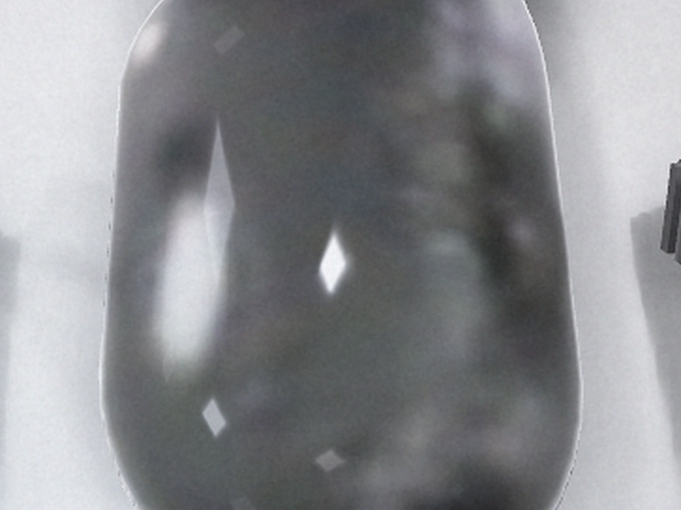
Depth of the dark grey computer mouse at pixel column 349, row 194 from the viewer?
0.083 meters.
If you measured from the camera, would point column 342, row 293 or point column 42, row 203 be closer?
Point column 342, row 293.
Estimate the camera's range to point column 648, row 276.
0.110 meters.
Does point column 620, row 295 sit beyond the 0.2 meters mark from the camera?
No.
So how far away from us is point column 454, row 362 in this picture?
0.080 meters.
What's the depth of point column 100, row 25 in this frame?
0.118 meters.
